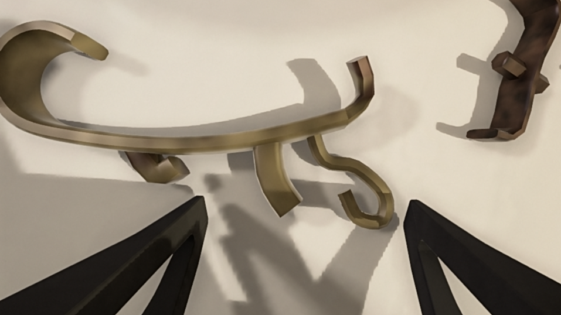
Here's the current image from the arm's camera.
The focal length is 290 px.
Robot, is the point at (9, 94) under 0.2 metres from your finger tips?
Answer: yes
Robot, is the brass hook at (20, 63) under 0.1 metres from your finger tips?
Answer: no
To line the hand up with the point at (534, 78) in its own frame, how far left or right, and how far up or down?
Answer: 0.086 metres to the right, 0.045 metres up
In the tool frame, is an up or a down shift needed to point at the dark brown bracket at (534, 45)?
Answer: up
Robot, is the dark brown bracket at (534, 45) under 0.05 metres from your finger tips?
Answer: no
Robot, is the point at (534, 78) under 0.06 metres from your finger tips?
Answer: no
